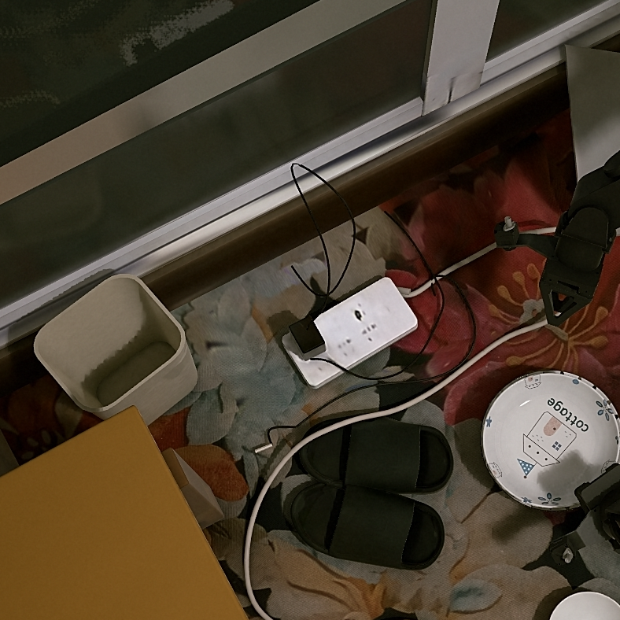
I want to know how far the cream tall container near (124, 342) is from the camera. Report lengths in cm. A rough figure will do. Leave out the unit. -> 214
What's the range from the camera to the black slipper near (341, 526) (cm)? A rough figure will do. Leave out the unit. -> 206
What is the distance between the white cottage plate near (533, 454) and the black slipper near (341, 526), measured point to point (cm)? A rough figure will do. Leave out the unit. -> 28
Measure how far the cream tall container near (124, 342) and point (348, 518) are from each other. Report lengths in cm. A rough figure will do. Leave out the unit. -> 40
